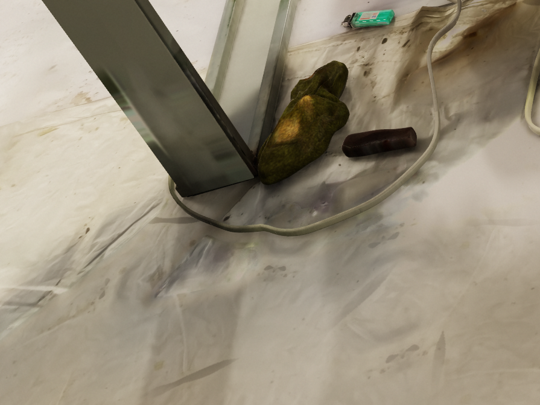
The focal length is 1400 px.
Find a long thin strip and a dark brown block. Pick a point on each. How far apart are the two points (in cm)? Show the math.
Long thin strip: at (291, 231), depth ≈ 178.2 cm
Dark brown block: at (399, 140), depth ≈ 178.8 cm
Gap in the image plane ≈ 17.9 cm
Depth gap = 178.8 − 178.2 = 0.6 cm
Total distance = √(gap in the image plane² + depth gap²) = √(17.9² + 0.6²) = 17.9 cm
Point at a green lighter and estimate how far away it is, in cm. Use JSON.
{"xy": [356, 20], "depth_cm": 203.9}
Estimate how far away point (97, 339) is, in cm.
183.8
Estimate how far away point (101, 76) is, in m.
1.812
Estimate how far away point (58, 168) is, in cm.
218.0
